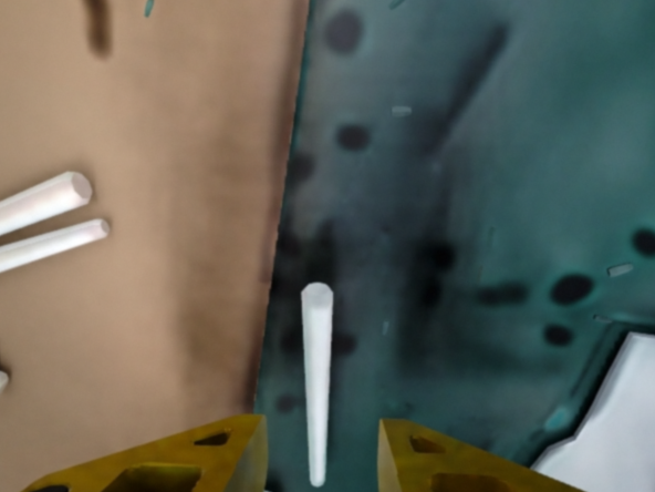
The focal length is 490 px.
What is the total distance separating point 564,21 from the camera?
0.075m

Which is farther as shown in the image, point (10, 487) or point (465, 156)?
point (10, 487)

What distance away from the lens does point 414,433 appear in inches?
3.23

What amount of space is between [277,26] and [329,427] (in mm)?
85

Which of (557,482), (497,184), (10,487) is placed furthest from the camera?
(10,487)

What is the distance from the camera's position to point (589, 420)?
0.104 meters

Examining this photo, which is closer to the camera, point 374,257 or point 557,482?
point 557,482

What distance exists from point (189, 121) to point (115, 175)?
0.054 ft

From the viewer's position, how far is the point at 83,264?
9.1cm

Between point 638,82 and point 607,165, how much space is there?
1.4cm

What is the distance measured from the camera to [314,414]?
104 millimetres

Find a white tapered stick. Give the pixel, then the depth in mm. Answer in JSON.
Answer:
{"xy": [321, 338], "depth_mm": 94}

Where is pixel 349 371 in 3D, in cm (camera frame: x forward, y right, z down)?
(10.6, 0.5, 2.7)

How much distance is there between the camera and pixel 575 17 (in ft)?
0.246

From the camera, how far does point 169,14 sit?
0.073 metres

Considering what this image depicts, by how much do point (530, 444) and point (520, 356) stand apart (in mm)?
26

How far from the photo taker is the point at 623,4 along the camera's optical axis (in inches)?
2.91

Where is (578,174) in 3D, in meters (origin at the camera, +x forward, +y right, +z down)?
(0.086, 0.044, -0.013)
